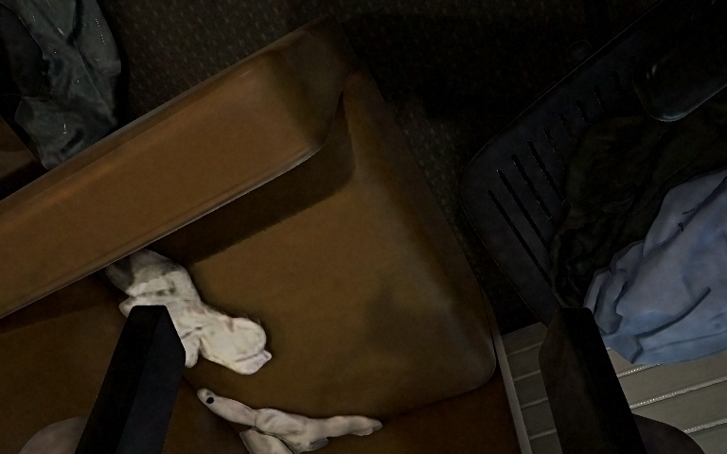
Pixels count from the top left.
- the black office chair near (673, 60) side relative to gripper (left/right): Right.
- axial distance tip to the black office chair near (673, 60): 260 mm.
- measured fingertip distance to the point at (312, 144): 385 mm.
